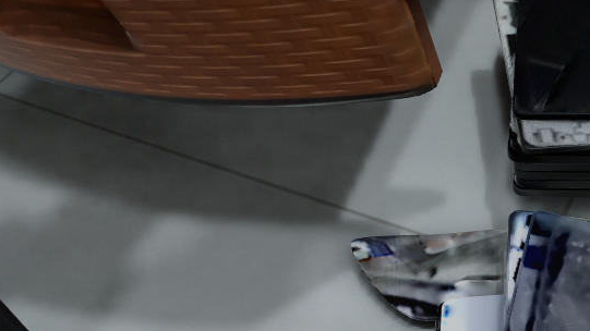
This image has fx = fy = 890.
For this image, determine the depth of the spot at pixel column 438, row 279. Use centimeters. 59.1
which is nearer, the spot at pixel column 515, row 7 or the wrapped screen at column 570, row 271 wrapped screen at column 570, row 271
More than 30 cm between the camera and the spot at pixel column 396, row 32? yes
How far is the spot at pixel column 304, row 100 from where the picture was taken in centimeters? 54.6
